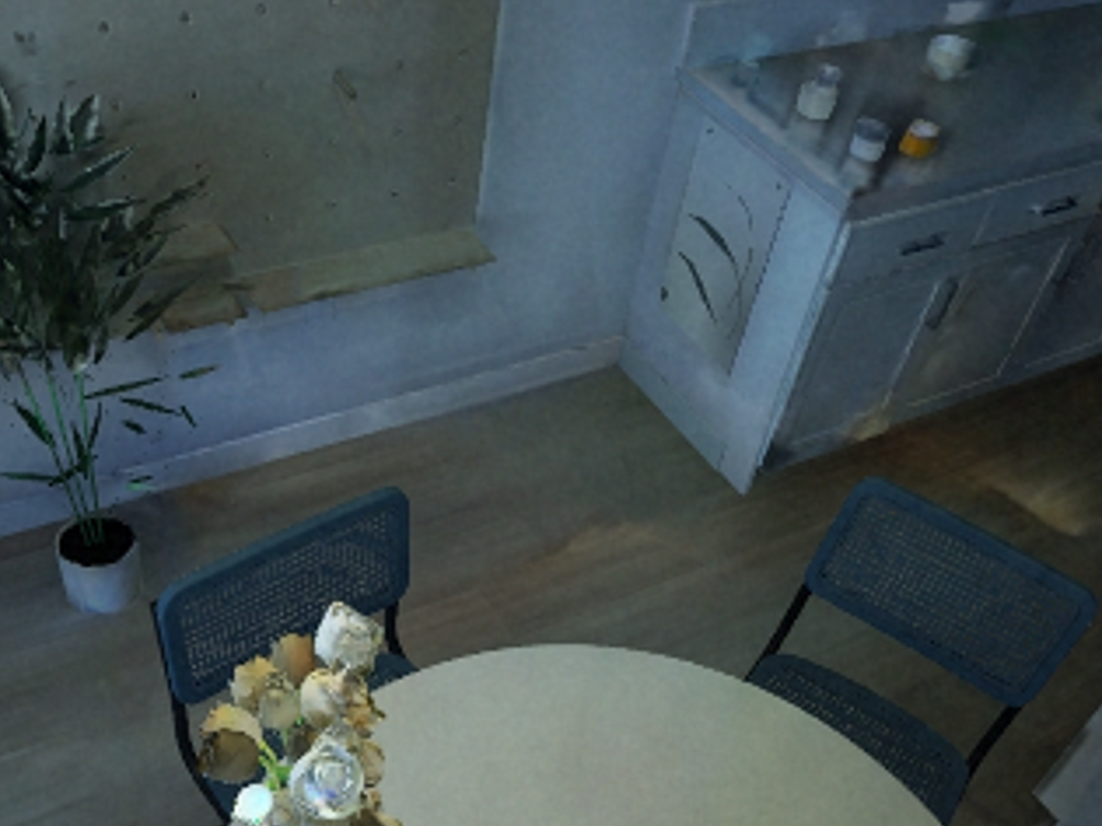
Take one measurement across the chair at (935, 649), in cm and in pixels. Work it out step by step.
True size ≈ 44.6 cm
Edge pixels: (811, 562), (1020, 710)
Size in the image = √((1020 − 811)² + (710 − 562)²) = 256 px
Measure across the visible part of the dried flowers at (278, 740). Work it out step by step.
True size ≈ 15.6 cm
Edge pixels: (203, 748), (374, 732)
Size in the image = √((374 − 203)² + (748 − 732)²) = 172 px
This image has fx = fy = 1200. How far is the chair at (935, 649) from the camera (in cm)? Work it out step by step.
Depth = focal length × true size / size in the image = 1200 × 44.6 / 256 = 209.1 cm
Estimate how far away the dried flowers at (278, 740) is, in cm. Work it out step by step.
Depth = focal length × true size / size in the image = 1200 × 15.6 / 172 = 108.8 cm
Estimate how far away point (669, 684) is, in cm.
188.5
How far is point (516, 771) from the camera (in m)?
1.74
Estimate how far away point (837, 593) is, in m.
2.24
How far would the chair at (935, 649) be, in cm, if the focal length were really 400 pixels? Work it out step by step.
Depth = focal length × true size / size in the image = 400 × 44.6 / 256 = 69.7 cm
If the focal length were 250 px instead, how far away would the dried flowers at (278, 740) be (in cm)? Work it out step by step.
Depth = focal length × true size / size in the image = 250 × 15.6 / 172 = 22.7 cm
